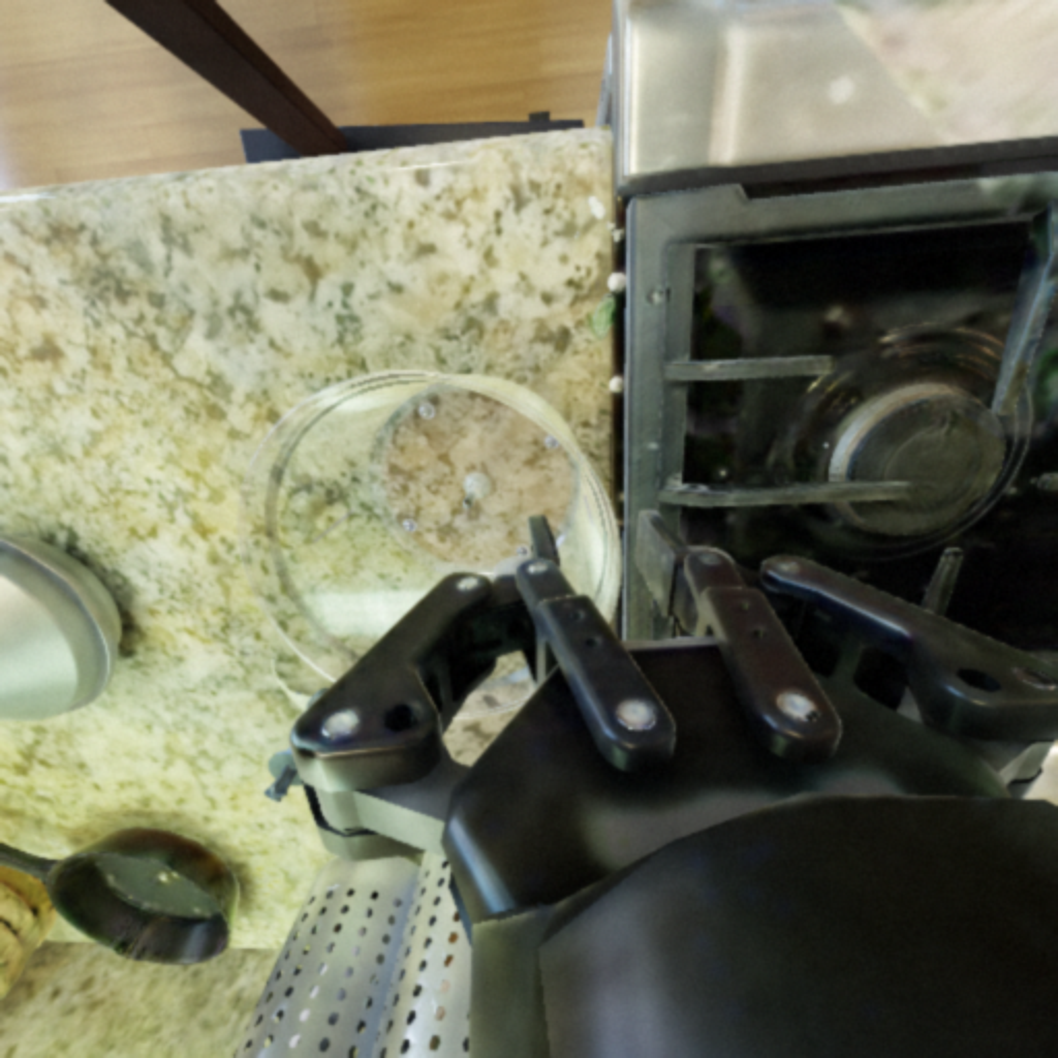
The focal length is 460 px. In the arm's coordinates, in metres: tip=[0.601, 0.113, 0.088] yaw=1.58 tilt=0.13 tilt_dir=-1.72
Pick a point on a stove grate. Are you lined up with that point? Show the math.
Stove grate: pixel (687, 228)
Where the gripper would land: (583, 485)
Offset right in the picture: about 0.040 m
Offset up in the picture: about 0.108 m
Picture right, in the arm's axes = (cos(yaw), sin(yaw)) = (cos(1.58), sin(1.58)) = (-0.009, 1.000)
Picture up, in the arm's axes = (-sin(yaw), cos(yaw)) = (-1.000, -0.009)
Move = offset right * picture right + offset up * picture up = 0.040 * (-0.009, 1.000) + 0.108 * (-1.000, -0.009) = (-0.108, 0.039) m
New position = tip + move = (0.601, 0.113) + (-0.108, 0.039) = (0.493, 0.152) m
Distance to move = sqrt((-0.108)^2 + 0.039^2) = 0.115 m
Lined up (within 0.02 m)? 0.115 >= 0.02, so no
